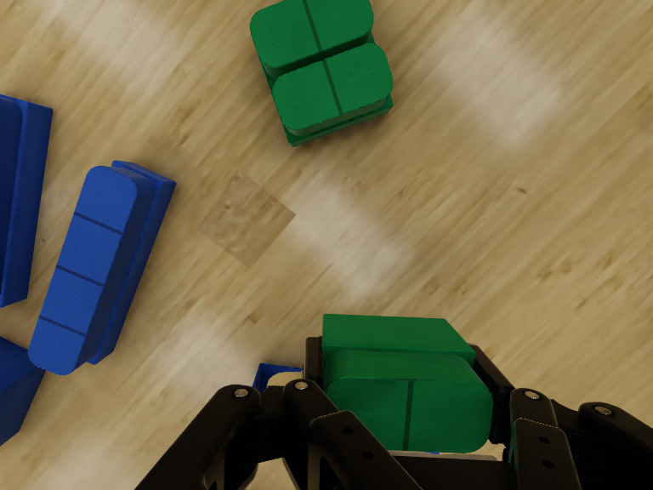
Of the point at [244, 31] and the green block at [362, 76], the one with the larger depth is the point at [244, 31].
The distance from the camera to the blue narrow block at [63, 342] comes out to twenty centimetres.
The real-world distance between the blue narrow block at [63, 342] and the green block at [362, 76] is approximately twenty-two centimetres.
The point at [239, 398] lies at a distance from the point at [78, 3] of about twenty-five centimetres.
The distance of the point at [161, 107] from the point at [192, 213] is about seven centimetres.
